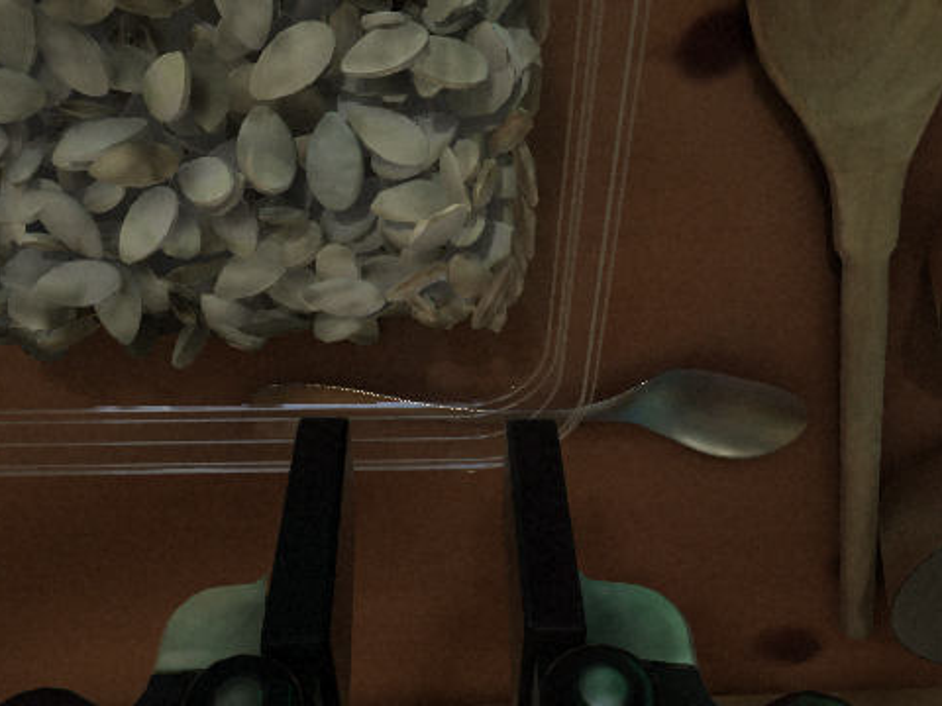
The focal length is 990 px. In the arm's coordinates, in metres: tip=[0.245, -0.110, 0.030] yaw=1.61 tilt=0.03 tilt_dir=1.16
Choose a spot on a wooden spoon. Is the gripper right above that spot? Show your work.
Wooden spoon: pixel (886, 59)
Spot straight below the gripper: (417, 165)
Offset right in the image ≈ 0.111 m
Offset up in the image ≈ 0.005 m
Image right, in the arm's axes = (cos(yaw), sin(yaw)) = (cos(1.61), sin(1.61)) = (-0.039, 0.999)
Image up, in the arm's axes = (-sin(yaw), cos(yaw)) = (-0.999, -0.039)
Move = offset right * image right + offset up * image up = 0.111 * (-0.039, 0.999) + 0.005 * (-0.999, -0.039) = (-0.009, 0.111) m
Goal = tip + move = (0.245, -0.110) + (-0.009, 0.111) = (0.236, 0.001) m
Distance to move = sqrt((-0.009)^2 + 0.111^2) = 0.111 m
Lined up (within 0.02 m)? 0.111 >= 0.02, so no
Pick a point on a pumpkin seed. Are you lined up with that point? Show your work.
Pumpkin seed: pixel (265, 138)
Spot straight below the gripper: (417, 165)
Offset right in the image ≈ -0.030 m
Offset up in the image ≈ 0.008 m
Image right, in the arm's axes = (cos(yaw), sin(yaw)) = (cos(1.61), sin(1.61)) = (-0.039, 0.999)
Image up, in the arm's axes = (-sin(yaw), cos(yaw)) = (-0.999, -0.039)
Move = offset right * image right + offset up * image up = -0.030 * (-0.039, 0.999) + 0.008 * (-0.999, -0.039) = (-0.007, -0.030) m
Goal = tip + move = (0.245, -0.110) + (-0.007, -0.030) = (0.238, -0.140) m
Distance to move = sqrt((-0.007)^2 + (-0.030)^2) = 0.031 m
Lined up (within 0.02 m)? 0.031 >= 0.02, so no
